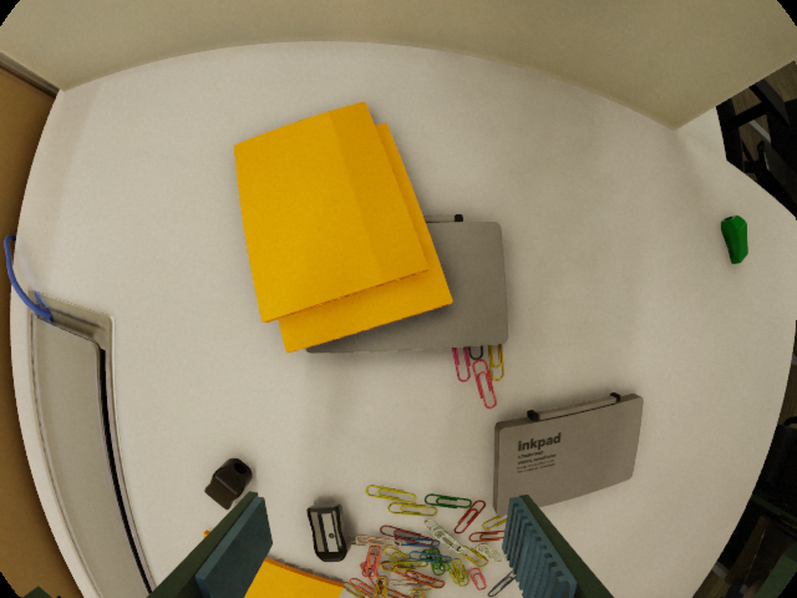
Q: Q: in the end effector's frame, how should the end effector translate to align with the green pencil sharpener located at 732,226?
A: Needs 25.1 cm right and 13.6 cm up to point at the green pencil sharpener located at 732,226.
Q: Q: in the end effector's frame, how should the end effector translate to align with the grey stamp pad case located at 589,434?
A: Needs 11.1 cm right and 0.6 cm up to point at the grey stamp pad case located at 589,434.
Q: Q: in the end effector's frame, how should the end effector translate to align with the black pencil sharpener located at 326,545?
A: Needs 3.6 cm left and 5.7 cm down to point at the black pencil sharpener located at 326,545.
Q: Q: in the end effector's frame, how should the end effector translate to align with the point at 585,328?
A: Needs 10.9 cm right and 6.6 cm up to point at the point at 585,328.
Q: Q: in the end effector's frame, how should the end effector translate to align with the point at 94,517?
A: Needs 27.5 cm left and 11.8 cm down to point at the point at 94,517.
Q: Q: in the end effector's frame, how should the end effector translate to align with the point at 324,573?
A: Needs 4.6 cm left and 10.3 cm down to point at the point at 324,573.
